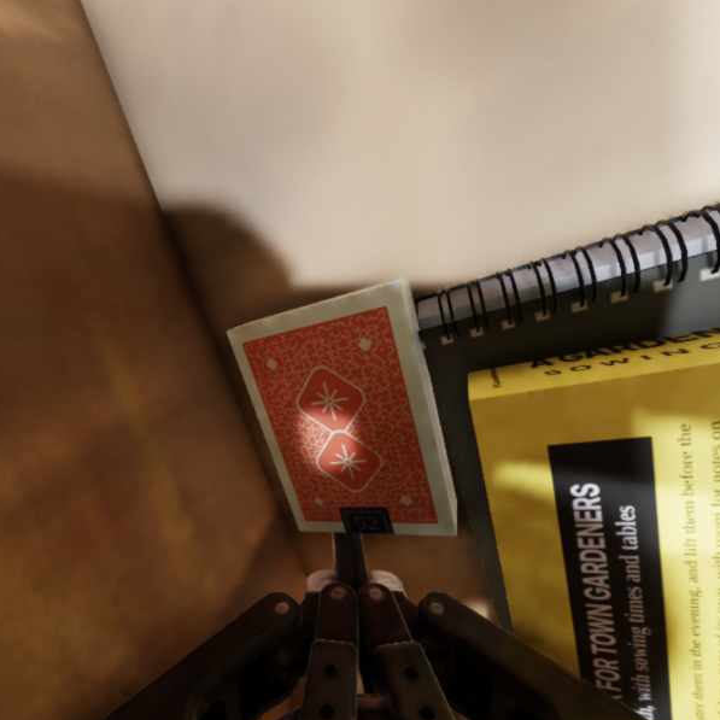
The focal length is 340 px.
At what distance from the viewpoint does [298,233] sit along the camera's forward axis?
12.4 cm

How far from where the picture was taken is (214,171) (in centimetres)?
12.5

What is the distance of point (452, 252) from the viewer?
0.379 feet

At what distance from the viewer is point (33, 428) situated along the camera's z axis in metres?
0.08

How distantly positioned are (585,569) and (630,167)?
104 millimetres

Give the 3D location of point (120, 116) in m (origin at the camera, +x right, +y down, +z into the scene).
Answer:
(-0.090, -0.088, 0.124)

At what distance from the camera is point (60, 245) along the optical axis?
9.3cm

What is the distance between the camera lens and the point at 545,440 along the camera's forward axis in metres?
0.09

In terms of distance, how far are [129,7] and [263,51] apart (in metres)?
0.05

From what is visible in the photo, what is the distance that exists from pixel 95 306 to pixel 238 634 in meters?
0.11

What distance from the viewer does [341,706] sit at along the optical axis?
6.9cm

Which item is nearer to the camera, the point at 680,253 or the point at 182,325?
the point at 680,253

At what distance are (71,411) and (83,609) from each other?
0.172 feet

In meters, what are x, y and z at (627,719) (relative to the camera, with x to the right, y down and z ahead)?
(0.058, 0.080, 0.078)

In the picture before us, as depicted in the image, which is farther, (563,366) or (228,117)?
(228,117)

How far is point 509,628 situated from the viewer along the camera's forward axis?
14.0cm

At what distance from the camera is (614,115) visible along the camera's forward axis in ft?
0.33

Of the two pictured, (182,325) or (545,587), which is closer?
(545,587)

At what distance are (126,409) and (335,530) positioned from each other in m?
0.09

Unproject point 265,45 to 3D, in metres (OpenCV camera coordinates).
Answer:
(-0.031, -0.095, 0.110)

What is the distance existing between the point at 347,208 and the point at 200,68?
0.07m
